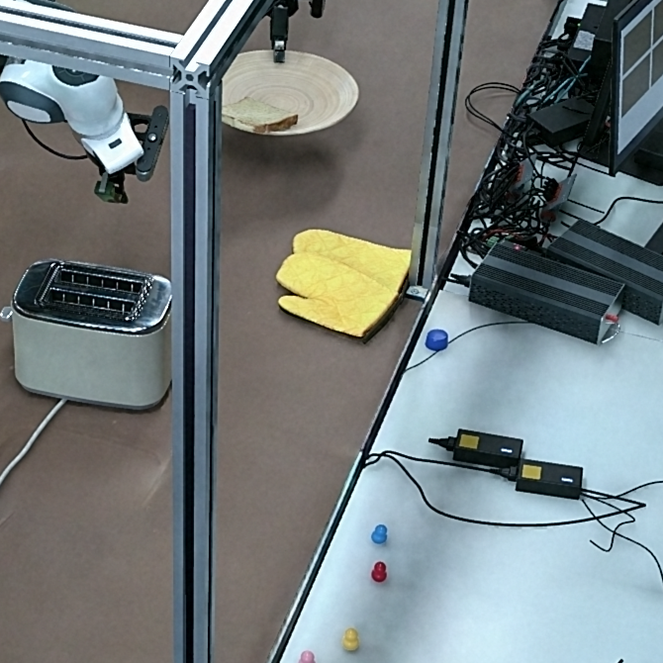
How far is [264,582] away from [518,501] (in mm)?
447

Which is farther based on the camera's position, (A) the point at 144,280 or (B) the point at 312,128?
(B) the point at 312,128

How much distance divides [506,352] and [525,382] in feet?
0.270

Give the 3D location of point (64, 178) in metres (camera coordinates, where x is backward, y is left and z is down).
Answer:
(-3.721, 0.504, -0.289)

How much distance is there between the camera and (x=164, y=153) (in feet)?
12.480

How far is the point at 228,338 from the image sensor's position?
3376mm

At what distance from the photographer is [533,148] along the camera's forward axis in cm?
389.4

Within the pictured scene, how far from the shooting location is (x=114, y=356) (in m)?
3.135

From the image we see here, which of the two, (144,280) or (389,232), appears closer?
(144,280)

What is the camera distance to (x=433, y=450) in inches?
125.97

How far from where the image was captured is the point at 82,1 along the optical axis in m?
4.241

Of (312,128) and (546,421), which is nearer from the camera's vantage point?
(546,421)

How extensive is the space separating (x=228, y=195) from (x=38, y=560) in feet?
3.276

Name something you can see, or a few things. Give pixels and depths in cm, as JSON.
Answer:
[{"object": "yellow oven mitt", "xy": [325, 278], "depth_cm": 347.3}, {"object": "monitor", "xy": [642, 70], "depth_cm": 364.5}, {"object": "power supply", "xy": [569, 287], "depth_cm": 346.2}]

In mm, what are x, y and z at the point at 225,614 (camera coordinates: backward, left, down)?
(-2883, 155, 413)

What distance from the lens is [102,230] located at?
141.75 inches

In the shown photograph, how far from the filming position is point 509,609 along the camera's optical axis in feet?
9.635

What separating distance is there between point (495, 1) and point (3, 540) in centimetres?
191.8
